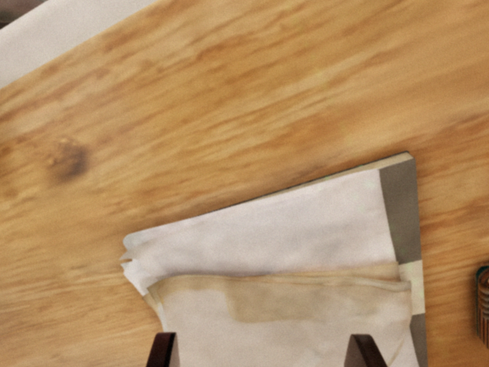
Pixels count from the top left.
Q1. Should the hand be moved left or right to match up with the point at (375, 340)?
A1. Right.

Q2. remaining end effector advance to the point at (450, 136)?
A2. Approx. 3.4 centimeters.

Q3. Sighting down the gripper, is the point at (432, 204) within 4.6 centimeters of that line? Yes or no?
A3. No.

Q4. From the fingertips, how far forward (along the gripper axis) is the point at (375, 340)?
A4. Approx. 4.7 centimeters.

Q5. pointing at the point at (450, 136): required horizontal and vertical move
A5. Right by 8.2 centimeters, up by 7.2 centimeters.

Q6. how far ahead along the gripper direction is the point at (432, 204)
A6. Approx. 3.9 centimeters.

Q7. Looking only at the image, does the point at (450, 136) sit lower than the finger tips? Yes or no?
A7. No.

